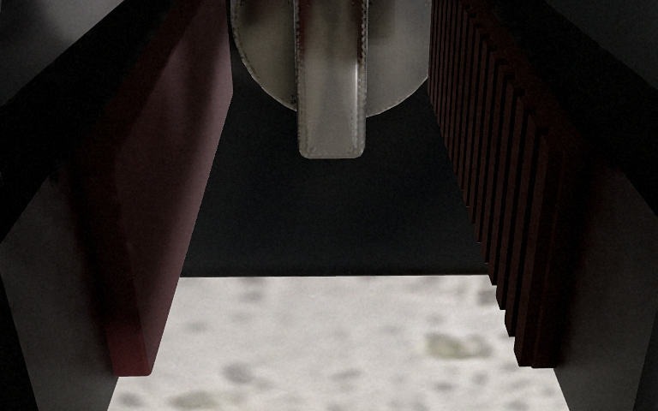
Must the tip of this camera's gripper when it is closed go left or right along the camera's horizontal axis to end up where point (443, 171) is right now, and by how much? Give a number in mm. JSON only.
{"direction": "right", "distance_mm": 28}

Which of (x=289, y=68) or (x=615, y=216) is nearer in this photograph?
(x=615, y=216)

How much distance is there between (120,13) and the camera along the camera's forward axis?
0.09 m

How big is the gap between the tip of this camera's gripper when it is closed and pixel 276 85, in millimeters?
27

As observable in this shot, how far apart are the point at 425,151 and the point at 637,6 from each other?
5.6 centimetres

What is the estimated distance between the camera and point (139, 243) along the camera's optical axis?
0.06m

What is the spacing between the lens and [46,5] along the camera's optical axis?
16.5 cm

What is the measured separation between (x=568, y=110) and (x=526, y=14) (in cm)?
2.7

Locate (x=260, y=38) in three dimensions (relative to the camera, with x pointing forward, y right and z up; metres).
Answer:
(0.140, -0.013, 0.031)

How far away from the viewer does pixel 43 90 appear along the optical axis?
0.07 meters

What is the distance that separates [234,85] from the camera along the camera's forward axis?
0.17 metres

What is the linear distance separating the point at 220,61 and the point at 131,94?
4.6cm

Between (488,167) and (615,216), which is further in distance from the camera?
(488,167)

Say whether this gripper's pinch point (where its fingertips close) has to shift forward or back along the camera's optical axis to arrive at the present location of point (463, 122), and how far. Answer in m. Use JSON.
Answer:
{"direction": "back", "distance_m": 0.028}

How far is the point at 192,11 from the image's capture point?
91mm

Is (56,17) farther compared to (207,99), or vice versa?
(56,17)

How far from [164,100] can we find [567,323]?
0.04 m

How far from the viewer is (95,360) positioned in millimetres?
60

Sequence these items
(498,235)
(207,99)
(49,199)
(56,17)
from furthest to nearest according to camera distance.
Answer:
(56,17) > (207,99) > (498,235) > (49,199)

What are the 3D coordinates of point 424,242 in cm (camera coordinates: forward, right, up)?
(19.5, 2.5, -1.0)

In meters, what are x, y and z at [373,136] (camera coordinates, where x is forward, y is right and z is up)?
(0.181, 0.010, 0.016)

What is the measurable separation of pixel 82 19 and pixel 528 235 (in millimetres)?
132

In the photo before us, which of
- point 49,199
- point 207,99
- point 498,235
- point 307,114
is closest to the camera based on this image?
point 49,199

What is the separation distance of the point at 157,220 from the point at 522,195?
33 millimetres

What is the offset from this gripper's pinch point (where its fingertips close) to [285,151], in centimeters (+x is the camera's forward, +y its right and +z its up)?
(6.3, -1.0, -1.4)

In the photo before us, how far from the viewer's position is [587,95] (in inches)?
2.46

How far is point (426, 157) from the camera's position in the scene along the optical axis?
0.602ft
